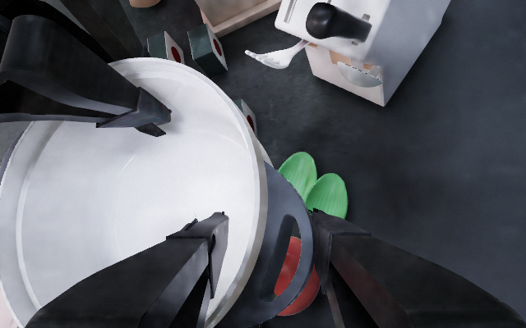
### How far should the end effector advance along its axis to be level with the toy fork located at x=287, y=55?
15.2 cm or so.

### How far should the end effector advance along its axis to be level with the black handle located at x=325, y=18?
6.0 cm or so.

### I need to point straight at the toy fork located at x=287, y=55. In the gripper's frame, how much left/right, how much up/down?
Move 1.6 cm right and 3.3 cm up.

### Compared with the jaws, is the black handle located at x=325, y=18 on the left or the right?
Looks like right.

